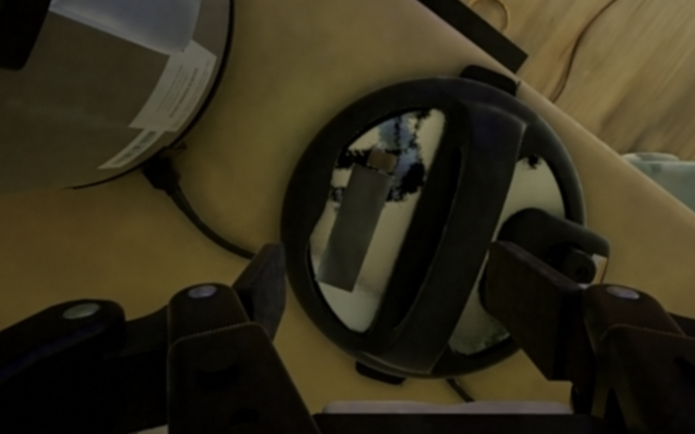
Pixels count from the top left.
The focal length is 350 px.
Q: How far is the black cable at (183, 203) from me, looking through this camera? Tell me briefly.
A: The depth is 11.0 in.
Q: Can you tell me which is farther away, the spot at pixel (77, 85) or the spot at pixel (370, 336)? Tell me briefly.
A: The spot at pixel (370, 336) is the more distant one.
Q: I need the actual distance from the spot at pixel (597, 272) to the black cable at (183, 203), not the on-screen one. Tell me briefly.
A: Looks like 13.2 in.
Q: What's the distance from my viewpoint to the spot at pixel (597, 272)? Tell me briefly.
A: It's roughly 10.9 in from the lens.
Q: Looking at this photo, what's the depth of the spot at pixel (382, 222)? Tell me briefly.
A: 10.8 in, roughly.
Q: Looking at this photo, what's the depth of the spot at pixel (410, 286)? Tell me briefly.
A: Depth: 10.6 in.
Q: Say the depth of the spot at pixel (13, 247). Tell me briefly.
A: Estimated at 12.7 in.
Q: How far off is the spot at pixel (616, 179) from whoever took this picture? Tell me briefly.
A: Close to 12.3 in.
